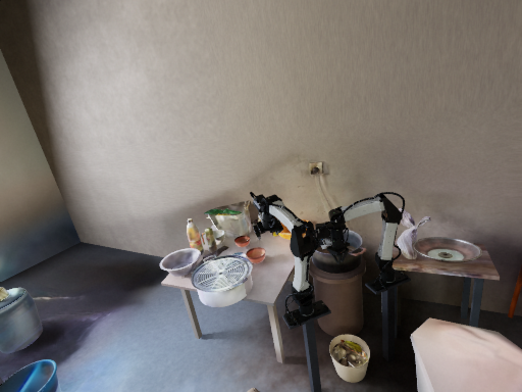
(1) What is the width of the waste bin @ column 350, row 376? Roughly is fine.
Solution: About 0.2 m
(2) depth from camera for the kitchen scraps @ column 355, row 357
Roughly is fine.
Solution: About 1.5 m
(3) Camera-to-round steamer rack range? Roughly is fine.
Solution: About 1.5 m
